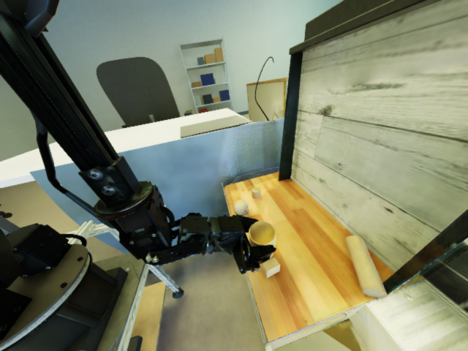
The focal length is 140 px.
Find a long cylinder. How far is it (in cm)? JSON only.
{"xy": [368, 272], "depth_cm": 22.3}
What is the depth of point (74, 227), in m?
1.247
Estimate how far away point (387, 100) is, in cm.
19.3
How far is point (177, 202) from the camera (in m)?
0.594
